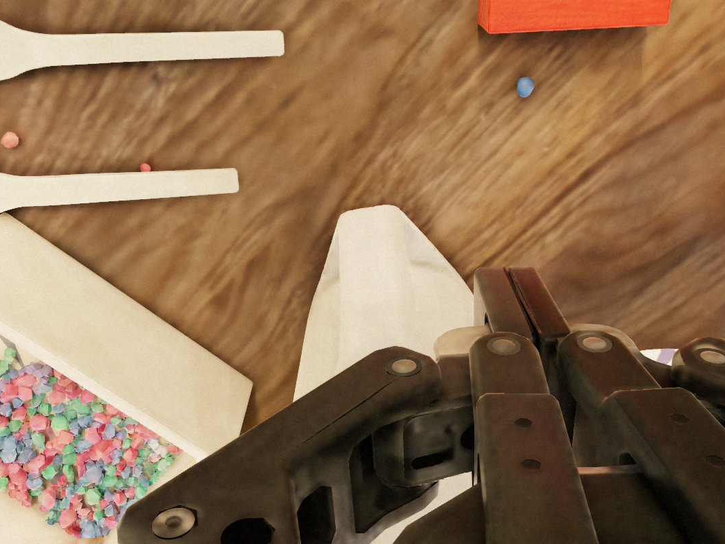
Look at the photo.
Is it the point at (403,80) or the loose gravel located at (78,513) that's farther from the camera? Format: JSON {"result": "loose gravel located at (78,513)"}
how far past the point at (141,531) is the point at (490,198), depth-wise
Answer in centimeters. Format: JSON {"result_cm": 21.1}
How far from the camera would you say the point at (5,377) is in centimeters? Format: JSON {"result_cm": 32.9}
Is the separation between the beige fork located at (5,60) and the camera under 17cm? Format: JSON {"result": false}
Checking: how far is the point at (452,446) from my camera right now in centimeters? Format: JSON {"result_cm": 12.4}
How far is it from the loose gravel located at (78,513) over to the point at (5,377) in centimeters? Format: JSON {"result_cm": 8.1}
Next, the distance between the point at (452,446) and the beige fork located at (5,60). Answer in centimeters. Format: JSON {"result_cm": 24.0}
